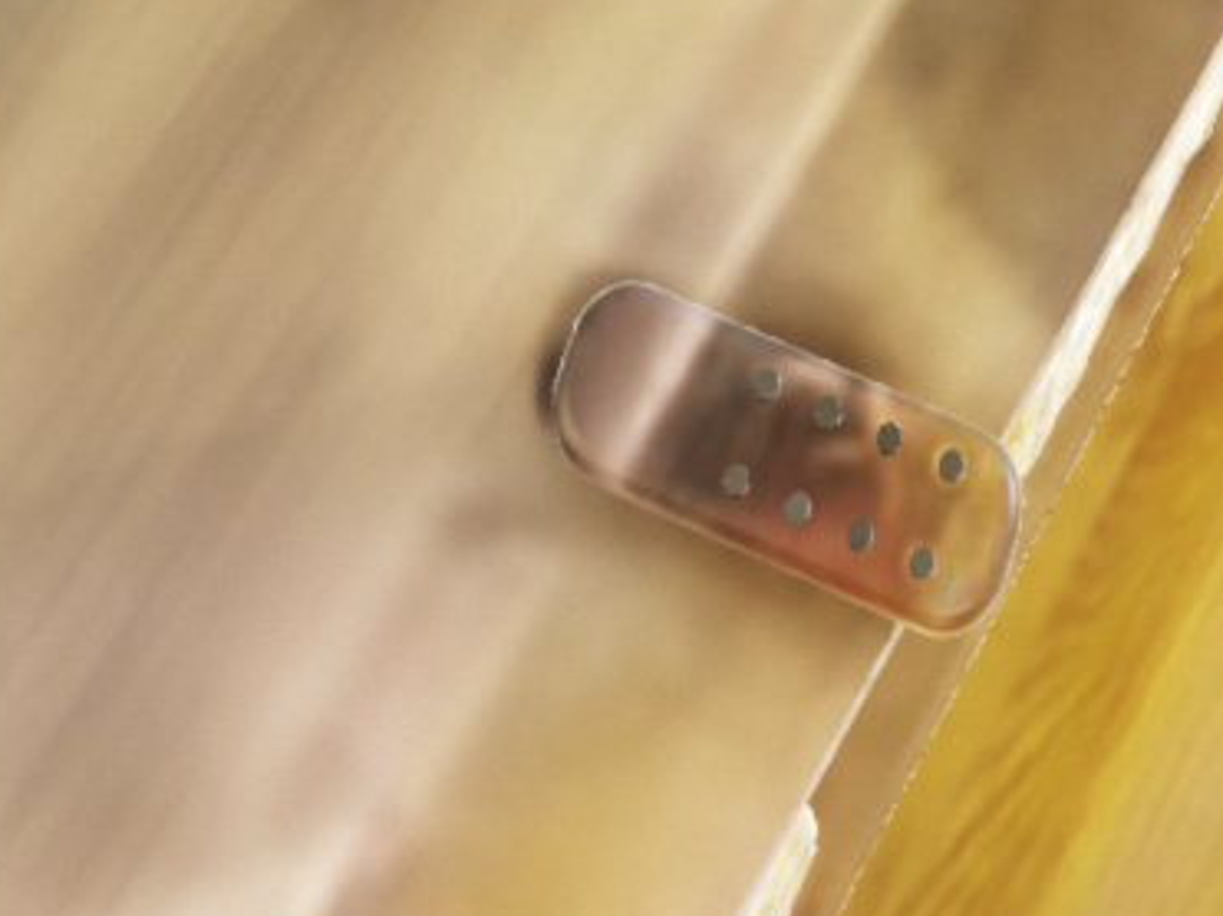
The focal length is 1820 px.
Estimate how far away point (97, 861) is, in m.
0.321
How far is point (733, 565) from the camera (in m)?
0.330
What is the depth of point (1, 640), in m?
0.331
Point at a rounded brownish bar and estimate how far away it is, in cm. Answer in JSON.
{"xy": [736, 453], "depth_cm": 31.4}
